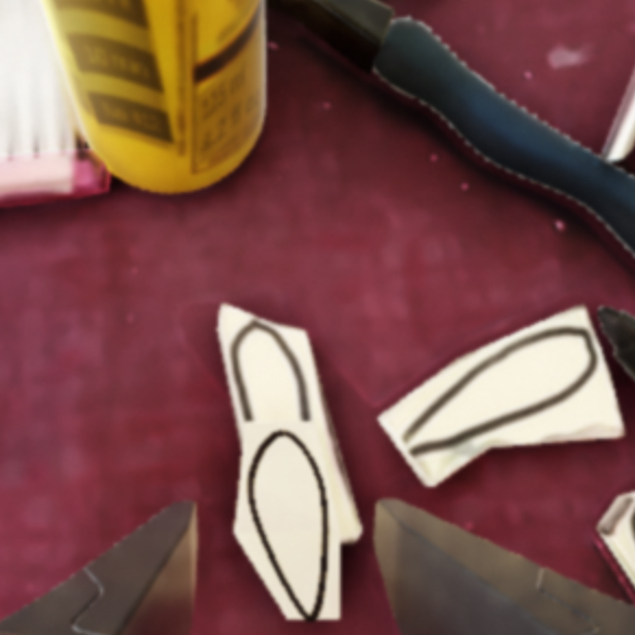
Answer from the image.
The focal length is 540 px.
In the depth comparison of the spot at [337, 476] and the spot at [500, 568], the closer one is the spot at [500, 568].
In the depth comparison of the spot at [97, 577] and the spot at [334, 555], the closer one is the spot at [97, 577].
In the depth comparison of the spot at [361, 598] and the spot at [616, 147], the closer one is the spot at [361, 598].
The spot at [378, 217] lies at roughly 15.0 cm from the camera.
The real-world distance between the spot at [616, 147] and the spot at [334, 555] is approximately 11.2 cm.
